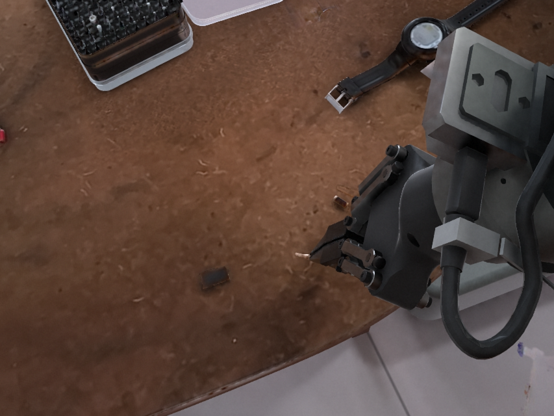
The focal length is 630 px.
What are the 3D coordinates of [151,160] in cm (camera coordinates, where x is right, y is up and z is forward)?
(-10.0, 3.8, 50.3)

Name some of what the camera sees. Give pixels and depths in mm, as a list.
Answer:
- dark rectangular scrap (219,277): 459 mm
- black watch (421,38): 507 mm
- red-tipped wire (0,135): 516 mm

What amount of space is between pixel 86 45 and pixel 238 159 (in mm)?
152

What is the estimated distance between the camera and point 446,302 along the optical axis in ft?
0.653

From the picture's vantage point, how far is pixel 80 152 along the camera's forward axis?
51.0cm

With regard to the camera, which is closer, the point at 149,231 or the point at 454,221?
the point at 454,221

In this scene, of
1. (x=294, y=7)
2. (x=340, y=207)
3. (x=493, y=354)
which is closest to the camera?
(x=493, y=354)

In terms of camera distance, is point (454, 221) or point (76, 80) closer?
point (454, 221)

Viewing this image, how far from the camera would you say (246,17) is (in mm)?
552

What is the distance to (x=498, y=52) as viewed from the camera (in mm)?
228

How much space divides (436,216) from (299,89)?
253 millimetres

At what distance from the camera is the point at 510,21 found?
0.532 m

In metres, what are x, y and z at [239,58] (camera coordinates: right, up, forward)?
(-0.032, 0.128, 0.536)

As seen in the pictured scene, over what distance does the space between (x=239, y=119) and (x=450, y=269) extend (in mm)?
333

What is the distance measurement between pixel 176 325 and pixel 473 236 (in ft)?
0.952

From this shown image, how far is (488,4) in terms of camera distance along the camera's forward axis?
537 millimetres

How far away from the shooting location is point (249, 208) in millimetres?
481

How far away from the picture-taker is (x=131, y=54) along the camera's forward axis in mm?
507
